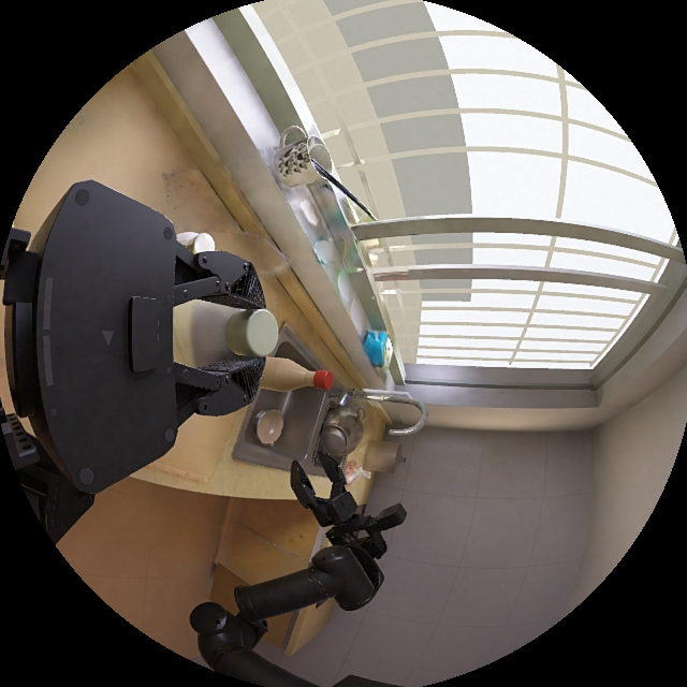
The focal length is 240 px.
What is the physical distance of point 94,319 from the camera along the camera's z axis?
37 millimetres

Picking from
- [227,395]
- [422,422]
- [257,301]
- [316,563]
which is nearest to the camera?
[227,395]

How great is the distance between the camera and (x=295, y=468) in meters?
0.408

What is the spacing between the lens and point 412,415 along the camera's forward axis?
1.476 metres

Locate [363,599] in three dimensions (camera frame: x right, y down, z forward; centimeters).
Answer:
(3.4, 43.8, 24.8)

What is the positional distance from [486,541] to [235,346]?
6.145 ft

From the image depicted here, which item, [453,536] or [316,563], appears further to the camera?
[453,536]

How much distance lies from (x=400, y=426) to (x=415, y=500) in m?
0.576

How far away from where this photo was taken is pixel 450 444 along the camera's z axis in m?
1.513

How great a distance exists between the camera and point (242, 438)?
516 mm

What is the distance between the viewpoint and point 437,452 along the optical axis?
1519mm

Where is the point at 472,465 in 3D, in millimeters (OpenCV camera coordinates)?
(896, 844, 1370)

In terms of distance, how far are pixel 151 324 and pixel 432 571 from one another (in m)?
1.929

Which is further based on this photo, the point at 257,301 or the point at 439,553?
the point at 439,553

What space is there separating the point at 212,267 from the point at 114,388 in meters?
0.080

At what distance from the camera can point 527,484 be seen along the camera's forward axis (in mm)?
1123

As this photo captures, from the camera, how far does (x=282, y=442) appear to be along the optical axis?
0.846 m

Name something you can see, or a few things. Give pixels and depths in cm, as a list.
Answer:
- brown cylinder (386,456): 129.8 cm
- steel tap (347,394): 87.0 cm
- blue package (376,353): 85.2 cm
- tan bottle (278,367): 42.1 cm
